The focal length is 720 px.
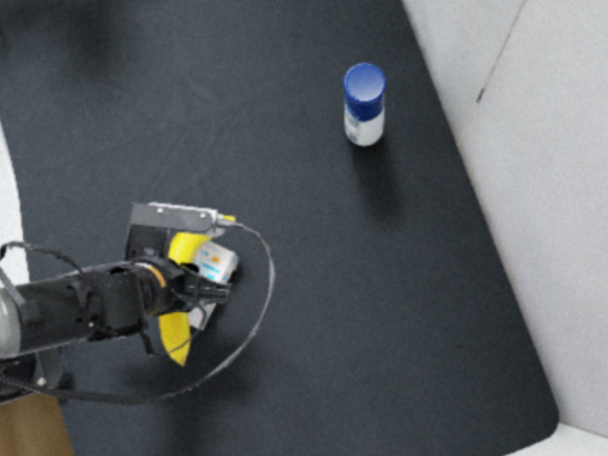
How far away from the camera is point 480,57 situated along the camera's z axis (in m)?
0.77

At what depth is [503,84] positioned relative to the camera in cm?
71.9

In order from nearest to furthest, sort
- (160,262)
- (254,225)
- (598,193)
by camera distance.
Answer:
(598,193)
(160,262)
(254,225)

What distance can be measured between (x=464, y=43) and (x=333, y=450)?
52.4 centimetres

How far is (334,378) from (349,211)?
22.0 cm

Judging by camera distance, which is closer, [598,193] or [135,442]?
[598,193]

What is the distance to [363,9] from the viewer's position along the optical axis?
1.02 metres

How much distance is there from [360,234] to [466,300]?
16.5cm

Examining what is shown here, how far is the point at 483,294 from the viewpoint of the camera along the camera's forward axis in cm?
93.5

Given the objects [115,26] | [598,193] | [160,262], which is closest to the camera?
[598,193]

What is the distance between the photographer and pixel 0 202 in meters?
1.13

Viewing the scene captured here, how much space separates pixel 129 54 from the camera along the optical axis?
3.390 feet

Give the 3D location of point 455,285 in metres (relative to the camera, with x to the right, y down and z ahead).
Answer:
(0.200, 0.076, 0.940)

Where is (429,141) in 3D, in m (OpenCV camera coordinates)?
(0.172, -0.118, 0.978)

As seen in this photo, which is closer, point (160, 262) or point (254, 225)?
point (160, 262)

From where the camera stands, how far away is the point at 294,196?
97.9 centimetres

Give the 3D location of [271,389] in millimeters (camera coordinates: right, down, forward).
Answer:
(-41, 208, 936)

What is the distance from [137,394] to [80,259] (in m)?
0.19

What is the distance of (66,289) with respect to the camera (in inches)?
24.42

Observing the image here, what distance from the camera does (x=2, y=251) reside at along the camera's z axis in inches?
23.32

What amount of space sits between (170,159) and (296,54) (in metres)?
0.23

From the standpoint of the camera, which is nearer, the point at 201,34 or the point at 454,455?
the point at 454,455

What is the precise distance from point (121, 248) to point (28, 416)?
2.973 ft
